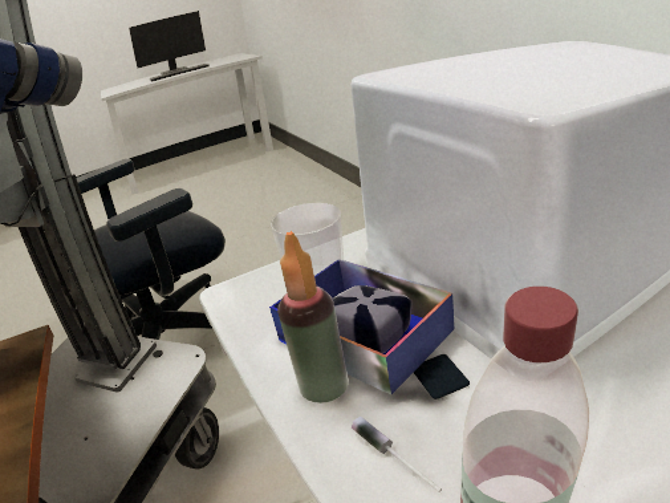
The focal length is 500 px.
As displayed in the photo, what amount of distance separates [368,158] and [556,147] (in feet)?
0.935

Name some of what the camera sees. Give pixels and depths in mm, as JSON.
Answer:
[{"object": "rolling chair", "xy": [142, 242], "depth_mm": 1582}, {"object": "black square slab", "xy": [446, 380], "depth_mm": 481}, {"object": "small screwdriver", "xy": [364, 425], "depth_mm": 436}, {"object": "green bottle", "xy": [328, 382], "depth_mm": 471}]

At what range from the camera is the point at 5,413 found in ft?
1.756

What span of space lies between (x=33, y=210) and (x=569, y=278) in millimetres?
957

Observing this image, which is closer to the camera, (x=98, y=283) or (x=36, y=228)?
(x=36, y=228)

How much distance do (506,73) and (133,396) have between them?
1046 mm

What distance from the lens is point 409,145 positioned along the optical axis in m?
0.516

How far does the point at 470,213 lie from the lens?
461mm

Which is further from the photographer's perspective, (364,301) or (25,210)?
(25,210)

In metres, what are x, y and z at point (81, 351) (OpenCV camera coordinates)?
(-0.654, 0.254, 1.168)

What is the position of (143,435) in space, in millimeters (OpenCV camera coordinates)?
(-418, 396, 989)

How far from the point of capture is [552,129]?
35.0 cm

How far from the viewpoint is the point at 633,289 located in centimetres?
50.5

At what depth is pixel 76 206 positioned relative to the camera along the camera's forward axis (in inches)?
41.19

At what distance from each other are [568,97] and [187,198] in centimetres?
114.2

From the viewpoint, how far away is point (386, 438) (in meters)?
0.418

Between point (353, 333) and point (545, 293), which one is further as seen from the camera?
point (353, 333)

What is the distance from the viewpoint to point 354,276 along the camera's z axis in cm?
62.2
